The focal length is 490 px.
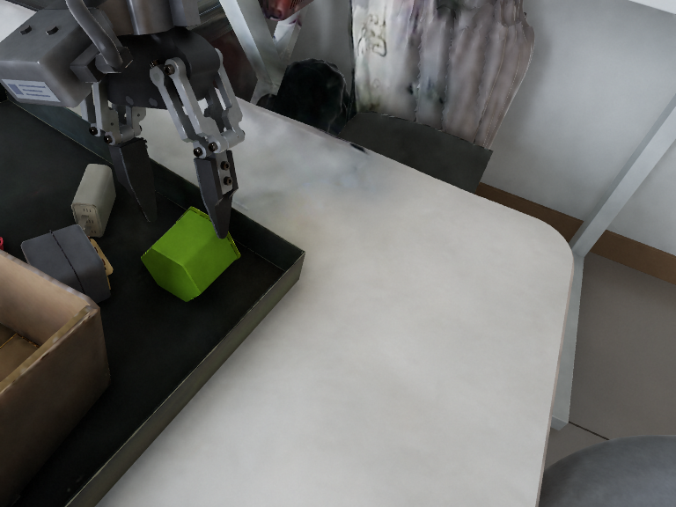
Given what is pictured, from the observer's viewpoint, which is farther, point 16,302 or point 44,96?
point 16,302

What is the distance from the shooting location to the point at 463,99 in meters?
0.754

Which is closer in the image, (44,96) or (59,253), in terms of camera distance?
(44,96)

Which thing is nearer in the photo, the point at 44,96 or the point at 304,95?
the point at 44,96

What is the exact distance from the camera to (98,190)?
0.369 metres

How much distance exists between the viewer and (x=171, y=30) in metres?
0.267

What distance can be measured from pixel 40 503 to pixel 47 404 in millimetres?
64

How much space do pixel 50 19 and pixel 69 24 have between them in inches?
0.73

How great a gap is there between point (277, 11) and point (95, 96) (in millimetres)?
484

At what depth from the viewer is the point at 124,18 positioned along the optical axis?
251 millimetres

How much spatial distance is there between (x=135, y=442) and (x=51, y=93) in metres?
0.186

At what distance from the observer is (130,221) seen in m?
0.401

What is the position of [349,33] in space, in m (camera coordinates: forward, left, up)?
(0.800, -0.018, 0.357)

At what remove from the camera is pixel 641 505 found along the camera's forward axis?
1.439ft

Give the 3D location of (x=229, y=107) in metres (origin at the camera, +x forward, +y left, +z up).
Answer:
(0.294, 0.065, 0.087)

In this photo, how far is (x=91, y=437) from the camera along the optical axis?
29.1 cm

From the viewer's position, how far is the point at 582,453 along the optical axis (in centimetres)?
50.7
